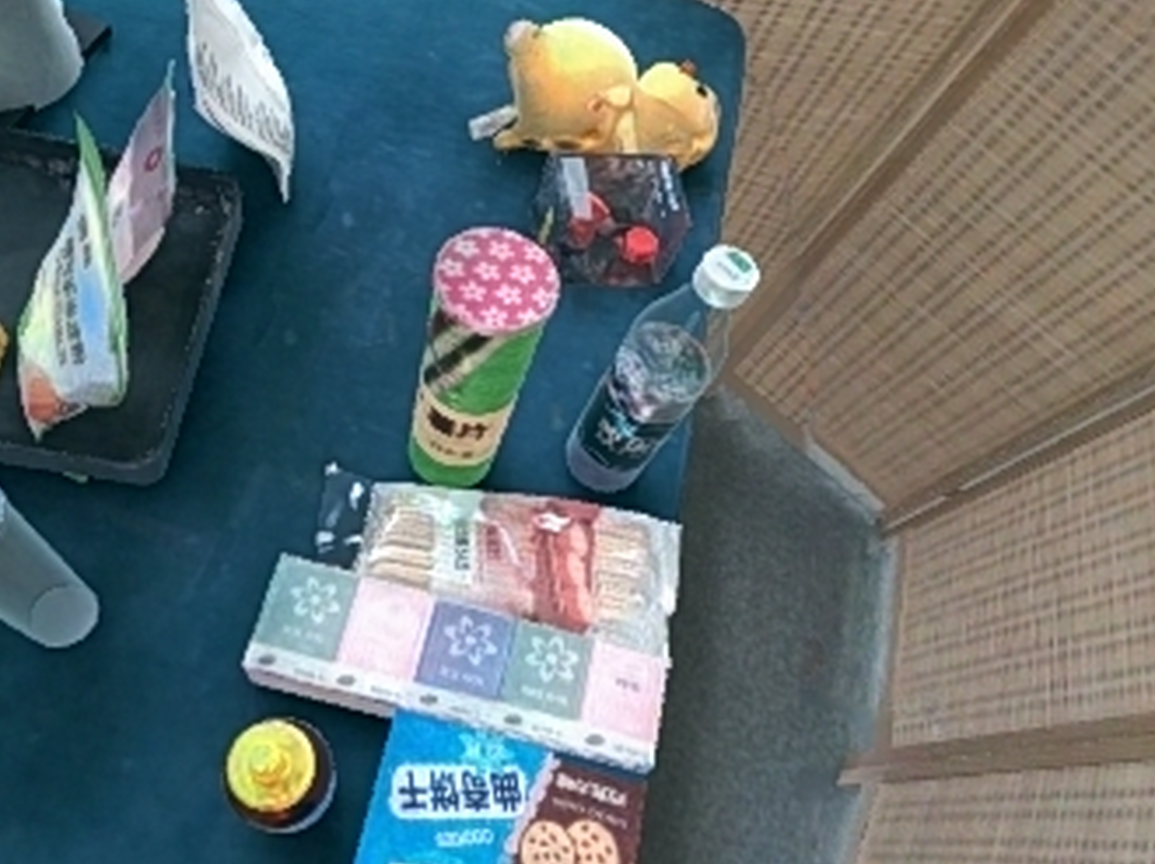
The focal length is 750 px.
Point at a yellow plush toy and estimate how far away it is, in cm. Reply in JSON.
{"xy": [596, 78], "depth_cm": 65.2}
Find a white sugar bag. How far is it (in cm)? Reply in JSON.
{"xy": [222, 36], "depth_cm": 55.0}
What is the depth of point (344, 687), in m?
0.463
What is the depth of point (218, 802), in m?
0.469
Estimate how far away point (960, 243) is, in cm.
108.9
